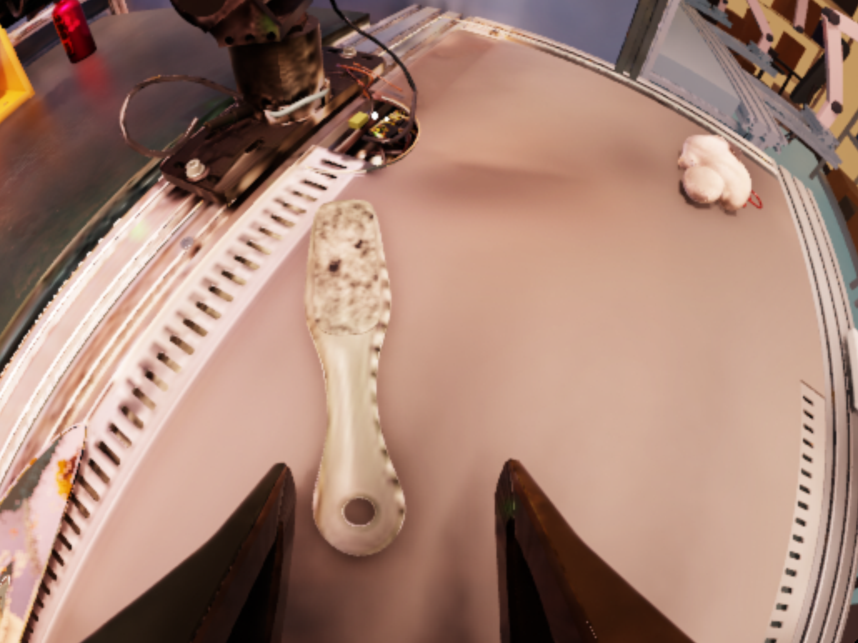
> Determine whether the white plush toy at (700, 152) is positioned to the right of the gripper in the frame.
yes
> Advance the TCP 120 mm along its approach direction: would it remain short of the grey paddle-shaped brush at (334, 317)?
no
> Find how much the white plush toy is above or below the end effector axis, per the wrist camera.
85 mm up
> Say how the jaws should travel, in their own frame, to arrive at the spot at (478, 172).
53 mm to the right, 48 mm up and 188 mm forward
